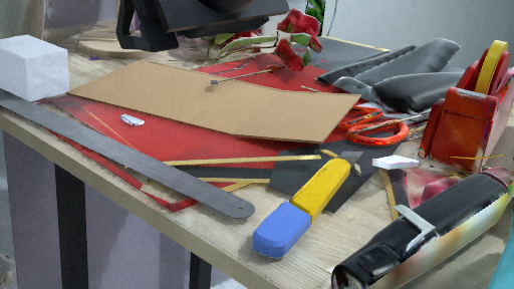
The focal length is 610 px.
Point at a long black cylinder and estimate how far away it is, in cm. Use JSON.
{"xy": [452, 207], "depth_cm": 47.7}
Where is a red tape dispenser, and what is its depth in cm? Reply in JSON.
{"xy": [461, 114], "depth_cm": 63.6}
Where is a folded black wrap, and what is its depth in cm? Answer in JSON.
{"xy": [403, 86], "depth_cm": 79.7}
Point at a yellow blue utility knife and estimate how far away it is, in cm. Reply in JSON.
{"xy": [327, 183], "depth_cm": 55.1}
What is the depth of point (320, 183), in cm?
55.0
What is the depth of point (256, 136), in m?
0.656
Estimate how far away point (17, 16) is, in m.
0.847
